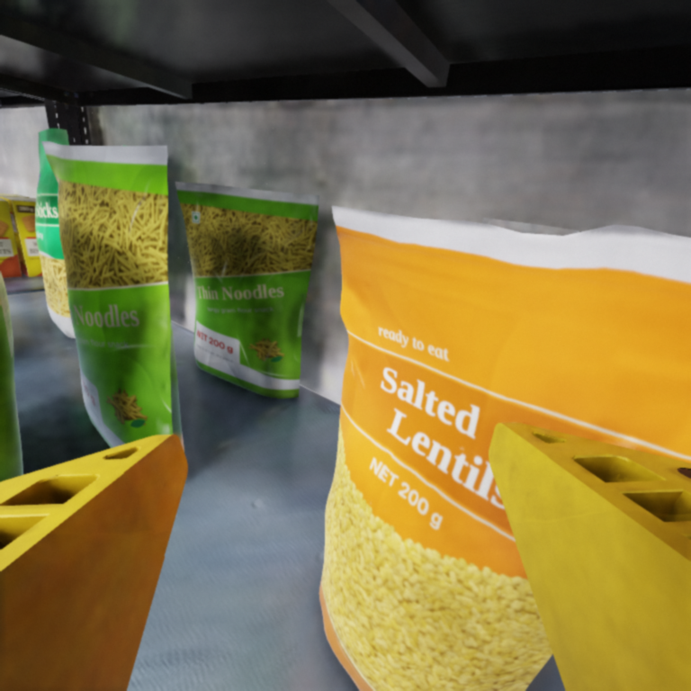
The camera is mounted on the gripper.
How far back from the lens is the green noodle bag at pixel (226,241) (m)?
0.442 m
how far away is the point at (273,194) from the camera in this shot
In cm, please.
41.0 cm
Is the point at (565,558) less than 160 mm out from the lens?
Yes
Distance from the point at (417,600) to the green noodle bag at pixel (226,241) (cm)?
41.5 cm
